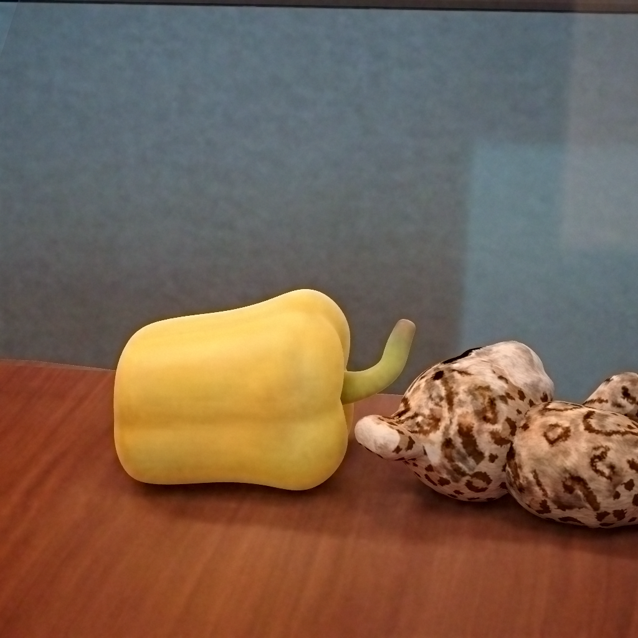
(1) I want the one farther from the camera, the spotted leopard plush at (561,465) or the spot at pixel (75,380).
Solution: The spot at pixel (75,380)
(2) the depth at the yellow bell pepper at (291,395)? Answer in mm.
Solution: 399 mm
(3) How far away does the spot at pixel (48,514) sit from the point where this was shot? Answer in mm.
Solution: 415 mm
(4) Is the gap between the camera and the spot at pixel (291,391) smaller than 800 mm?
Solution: Yes
